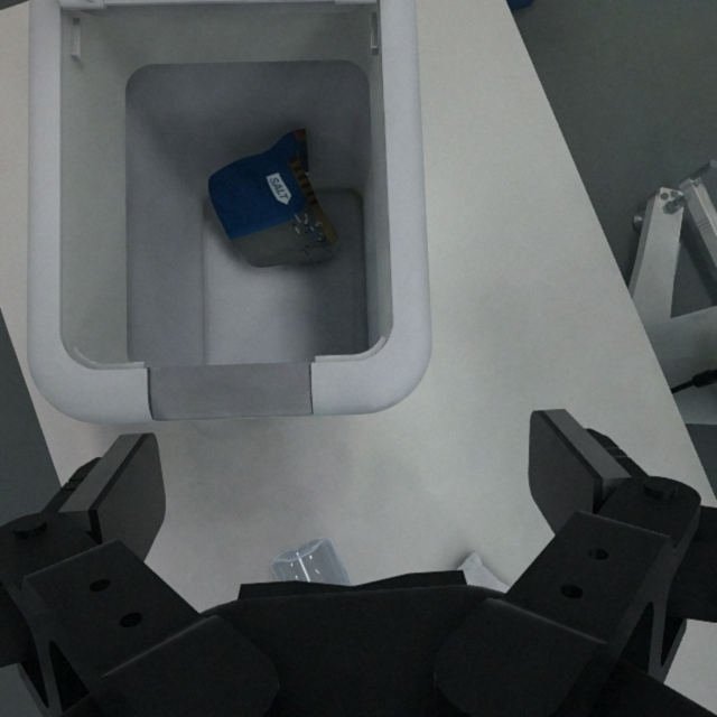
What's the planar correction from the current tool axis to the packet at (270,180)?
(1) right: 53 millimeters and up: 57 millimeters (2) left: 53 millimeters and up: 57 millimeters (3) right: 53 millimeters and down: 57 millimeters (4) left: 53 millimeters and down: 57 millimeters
2
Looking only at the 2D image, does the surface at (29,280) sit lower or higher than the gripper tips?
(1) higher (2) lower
1
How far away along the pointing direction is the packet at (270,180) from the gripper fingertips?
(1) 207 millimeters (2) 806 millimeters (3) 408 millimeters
3
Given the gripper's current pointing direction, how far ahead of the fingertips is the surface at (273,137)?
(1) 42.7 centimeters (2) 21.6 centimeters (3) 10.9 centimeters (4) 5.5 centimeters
1
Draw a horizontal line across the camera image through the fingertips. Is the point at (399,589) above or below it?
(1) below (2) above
1
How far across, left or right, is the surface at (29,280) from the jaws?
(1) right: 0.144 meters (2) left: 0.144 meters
2
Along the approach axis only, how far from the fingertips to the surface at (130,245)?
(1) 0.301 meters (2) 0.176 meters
1
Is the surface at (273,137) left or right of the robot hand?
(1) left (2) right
1
